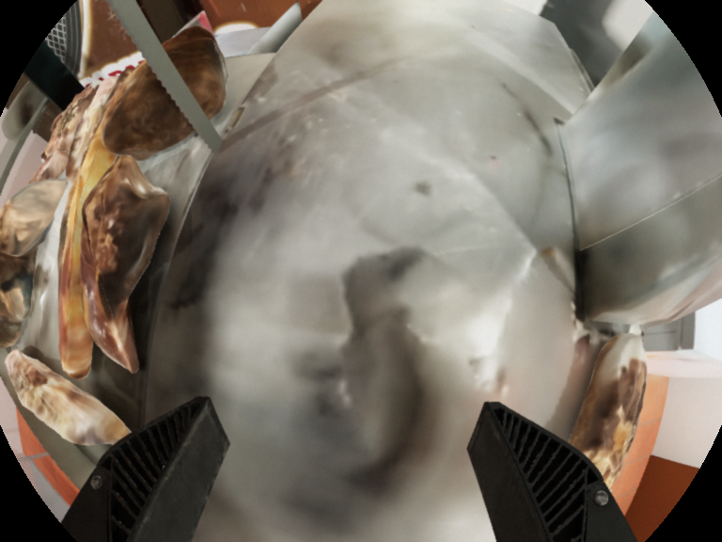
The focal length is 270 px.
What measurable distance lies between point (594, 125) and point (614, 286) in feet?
0.456

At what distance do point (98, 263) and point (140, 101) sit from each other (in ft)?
0.425

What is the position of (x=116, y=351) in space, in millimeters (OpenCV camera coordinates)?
(-182, 60, 136)

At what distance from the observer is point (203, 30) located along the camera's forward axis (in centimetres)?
16.3

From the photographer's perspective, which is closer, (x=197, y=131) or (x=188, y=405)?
(x=188, y=405)

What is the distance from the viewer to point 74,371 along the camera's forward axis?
122mm

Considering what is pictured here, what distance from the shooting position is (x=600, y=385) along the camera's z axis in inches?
4.98

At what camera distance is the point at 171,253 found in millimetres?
166

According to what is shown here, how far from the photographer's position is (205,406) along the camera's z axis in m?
0.069

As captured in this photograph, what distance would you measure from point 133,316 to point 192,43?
0.805ft

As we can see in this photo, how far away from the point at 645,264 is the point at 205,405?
22.2 centimetres

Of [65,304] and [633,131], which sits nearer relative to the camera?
[633,131]

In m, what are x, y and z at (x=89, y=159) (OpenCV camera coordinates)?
(-0.277, -0.114, 0.158)

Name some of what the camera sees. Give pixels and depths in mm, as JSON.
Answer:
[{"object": "cut rib", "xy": [106, 430], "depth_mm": 109}, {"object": "saw blade", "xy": [154, 59], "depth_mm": 87}]

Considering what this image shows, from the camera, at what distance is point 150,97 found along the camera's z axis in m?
0.135

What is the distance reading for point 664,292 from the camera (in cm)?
8.2

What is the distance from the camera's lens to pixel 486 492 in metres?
0.058

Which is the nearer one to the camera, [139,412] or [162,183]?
[139,412]
